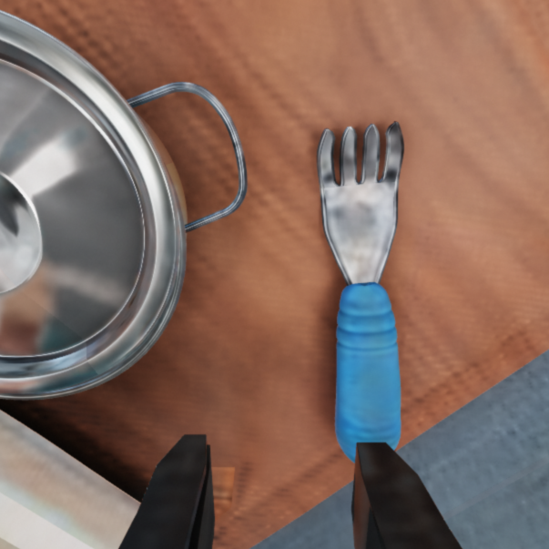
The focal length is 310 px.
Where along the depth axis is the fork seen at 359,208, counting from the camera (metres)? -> Close to 0.103m.
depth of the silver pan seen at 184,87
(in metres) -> That's 0.064m.
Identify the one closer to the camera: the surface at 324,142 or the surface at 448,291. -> The nearer one is the surface at 324,142.
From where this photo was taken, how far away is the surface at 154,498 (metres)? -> Its depth is about 0.076m.
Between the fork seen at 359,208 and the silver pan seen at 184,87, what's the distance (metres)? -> approx 0.066m
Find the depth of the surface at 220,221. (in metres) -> Approximately 0.107m.
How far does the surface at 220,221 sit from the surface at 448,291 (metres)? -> Looks like 0.088m.
